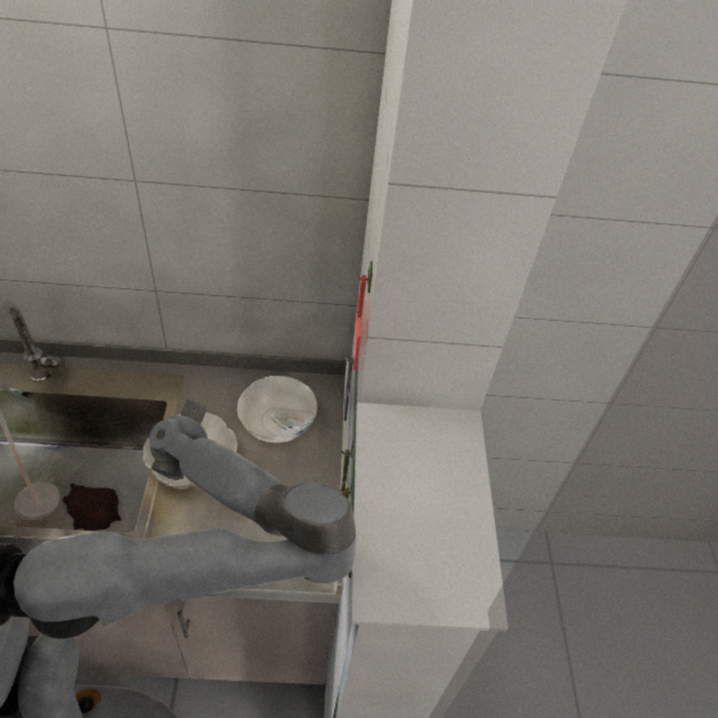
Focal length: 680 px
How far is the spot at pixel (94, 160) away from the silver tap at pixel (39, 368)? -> 0.6m
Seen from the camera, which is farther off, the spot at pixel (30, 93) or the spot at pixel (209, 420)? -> The spot at pixel (209, 420)
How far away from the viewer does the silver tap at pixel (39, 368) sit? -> 1.7m
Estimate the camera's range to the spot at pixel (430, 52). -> 0.8m
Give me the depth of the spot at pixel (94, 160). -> 1.3m
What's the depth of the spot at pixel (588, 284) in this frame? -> 1.6m
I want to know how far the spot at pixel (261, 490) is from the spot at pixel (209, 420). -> 0.6m
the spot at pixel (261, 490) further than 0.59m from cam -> Yes
